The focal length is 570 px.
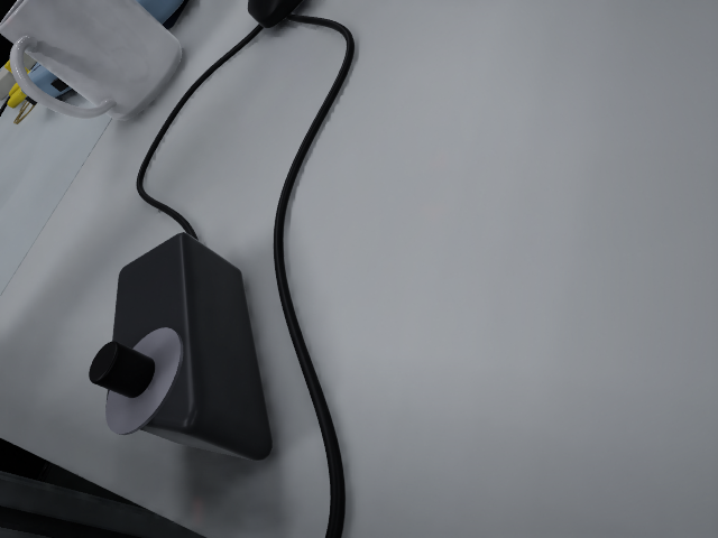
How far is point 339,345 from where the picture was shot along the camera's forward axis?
0.542 feet

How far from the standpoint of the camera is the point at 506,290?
0.139m

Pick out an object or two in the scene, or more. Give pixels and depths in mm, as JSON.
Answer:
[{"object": "dark grey control box", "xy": [198, 303], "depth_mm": 174}, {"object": "white mug", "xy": [135, 57], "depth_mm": 387}]

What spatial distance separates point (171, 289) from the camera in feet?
0.592

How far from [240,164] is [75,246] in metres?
0.151

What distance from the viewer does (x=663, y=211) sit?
0.409ft

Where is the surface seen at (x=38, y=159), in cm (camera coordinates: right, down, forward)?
(-30.9, -10.6, 54.6)

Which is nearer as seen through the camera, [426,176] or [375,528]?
[375,528]

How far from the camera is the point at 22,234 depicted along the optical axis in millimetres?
442

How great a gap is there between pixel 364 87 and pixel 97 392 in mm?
171

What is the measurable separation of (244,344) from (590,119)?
0.397 feet

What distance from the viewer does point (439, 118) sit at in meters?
0.191

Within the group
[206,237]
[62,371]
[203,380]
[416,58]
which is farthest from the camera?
[62,371]

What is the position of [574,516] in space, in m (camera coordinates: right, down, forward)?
(0.040, 0.046, 0.105)

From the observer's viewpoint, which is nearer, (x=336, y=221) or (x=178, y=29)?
(x=336, y=221)

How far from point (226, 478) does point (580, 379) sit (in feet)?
0.346

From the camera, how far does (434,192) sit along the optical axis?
0.570 feet

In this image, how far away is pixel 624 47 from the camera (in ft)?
0.513
